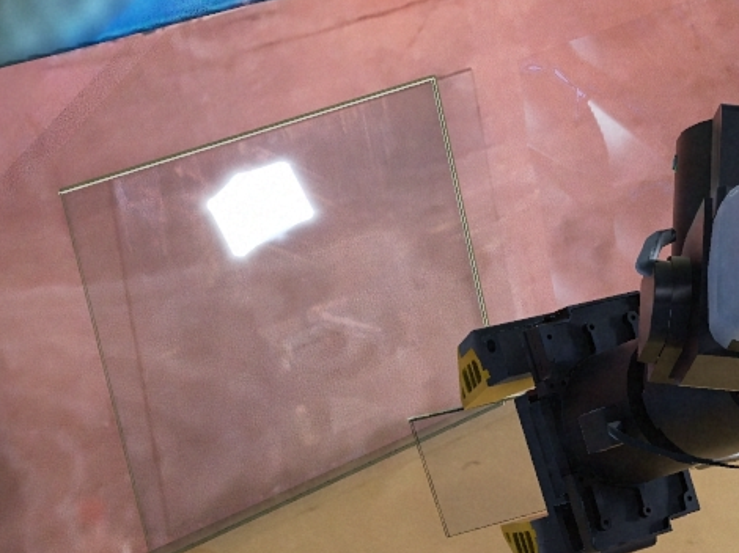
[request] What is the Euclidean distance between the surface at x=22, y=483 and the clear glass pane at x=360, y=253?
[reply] Straight-line distance, the surface at x=22, y=483 to the clear glass pane at x=360, y=253: 23.4 centimeters.
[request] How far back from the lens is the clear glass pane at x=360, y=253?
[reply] The clear glass pane at x=360, y=253 appears at a camera distance of 116.1 centimeters.
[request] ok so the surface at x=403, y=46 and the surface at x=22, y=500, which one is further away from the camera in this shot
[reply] Between the surface at x=22, y=500 and the surface at x=403, y=46, the one that lies farther from the camera is the surface at x=403, y=46.
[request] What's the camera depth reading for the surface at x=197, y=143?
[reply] From the lens, the surface at x=197, y=143 is about 109.2 centimeters away.
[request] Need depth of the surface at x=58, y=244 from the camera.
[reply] The depth of the surface at x=58, y=244 is 103.5 centimeters.
